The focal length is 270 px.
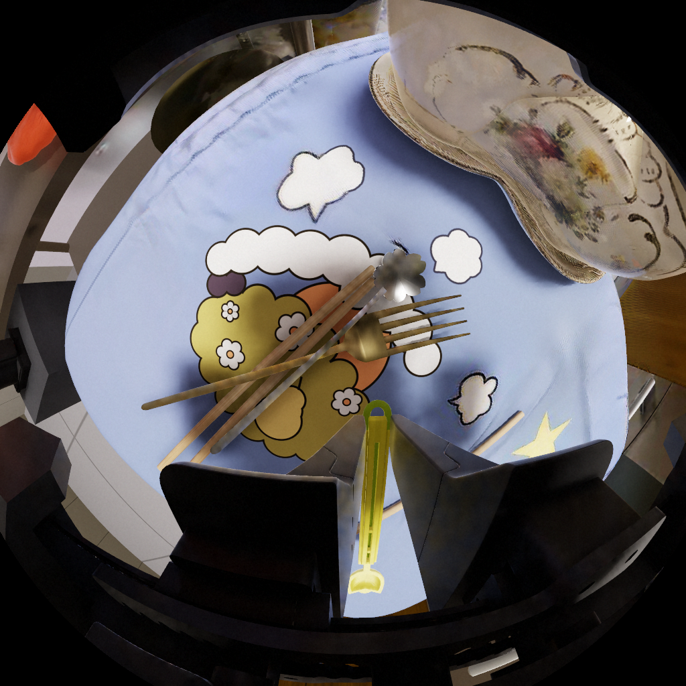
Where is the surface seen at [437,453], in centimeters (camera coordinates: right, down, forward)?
(2.4, 2.8, 6.3)

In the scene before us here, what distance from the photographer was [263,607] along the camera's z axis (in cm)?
2.5

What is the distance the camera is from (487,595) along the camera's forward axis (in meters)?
0.027

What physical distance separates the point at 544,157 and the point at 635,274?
0.210 ft

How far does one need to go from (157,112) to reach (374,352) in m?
0.718

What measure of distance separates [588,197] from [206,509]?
0.469ft

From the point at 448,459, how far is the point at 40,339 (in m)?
0.402

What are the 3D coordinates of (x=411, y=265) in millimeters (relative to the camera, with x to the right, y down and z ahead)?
(36, -40, 133)

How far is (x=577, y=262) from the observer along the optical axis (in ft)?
0.407

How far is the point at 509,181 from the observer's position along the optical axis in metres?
0.105

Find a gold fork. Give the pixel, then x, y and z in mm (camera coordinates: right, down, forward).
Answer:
(361,335), at (10, -4, 144)

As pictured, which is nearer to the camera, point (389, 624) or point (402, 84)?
point (389, 624)

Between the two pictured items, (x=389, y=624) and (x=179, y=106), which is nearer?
(x=389, y=624)

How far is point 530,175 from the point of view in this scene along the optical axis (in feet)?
0.276

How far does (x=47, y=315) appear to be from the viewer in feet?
0.635

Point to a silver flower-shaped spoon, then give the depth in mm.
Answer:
[406,281], 138 mm

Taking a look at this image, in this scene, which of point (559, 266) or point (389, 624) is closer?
point (389, 624)

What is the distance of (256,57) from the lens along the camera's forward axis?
1.061 feet

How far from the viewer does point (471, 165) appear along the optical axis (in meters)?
0.113
